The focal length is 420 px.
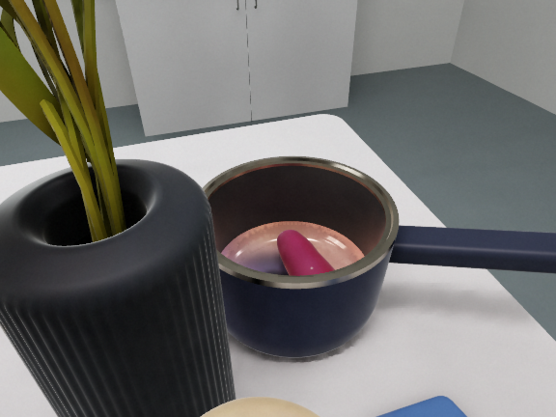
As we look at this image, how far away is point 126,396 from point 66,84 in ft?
0.415

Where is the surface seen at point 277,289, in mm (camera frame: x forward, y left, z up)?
(271, 0, -52)

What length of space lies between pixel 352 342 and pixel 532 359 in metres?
0.137

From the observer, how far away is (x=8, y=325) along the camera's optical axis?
153 millimetres

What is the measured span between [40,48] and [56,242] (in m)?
0.081

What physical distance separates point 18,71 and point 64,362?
0.110 meters

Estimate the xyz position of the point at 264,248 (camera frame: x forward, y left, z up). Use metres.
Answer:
(0.420, 0.014, -0.040)

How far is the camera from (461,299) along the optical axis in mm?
381

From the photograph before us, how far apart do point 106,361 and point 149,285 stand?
0.125 ft

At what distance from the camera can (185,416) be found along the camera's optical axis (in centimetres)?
20.2

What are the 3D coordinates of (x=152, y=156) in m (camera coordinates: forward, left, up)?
(0.594, 0.178, 0.073)

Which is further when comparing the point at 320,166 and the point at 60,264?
the point at 320,166

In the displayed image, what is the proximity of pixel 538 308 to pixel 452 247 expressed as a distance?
1.246 meters

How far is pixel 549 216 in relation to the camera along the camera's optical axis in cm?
168.7

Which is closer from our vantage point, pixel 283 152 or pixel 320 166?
pixel 320 166

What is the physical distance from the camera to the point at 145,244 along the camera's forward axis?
6.02 inches

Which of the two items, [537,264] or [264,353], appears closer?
[537,264]

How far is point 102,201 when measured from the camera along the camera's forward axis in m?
0.188

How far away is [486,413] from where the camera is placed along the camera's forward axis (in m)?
0.299

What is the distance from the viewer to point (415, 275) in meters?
0.405

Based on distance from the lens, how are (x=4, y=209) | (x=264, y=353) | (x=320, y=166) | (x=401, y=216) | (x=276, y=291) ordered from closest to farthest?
(x=4, y=209), (x=276, y=291), (x=264, y=353), (x=320, y=166), (x=401, y=216)

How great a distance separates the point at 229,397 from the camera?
245 millimetres

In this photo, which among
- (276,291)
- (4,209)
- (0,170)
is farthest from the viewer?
(0,170)
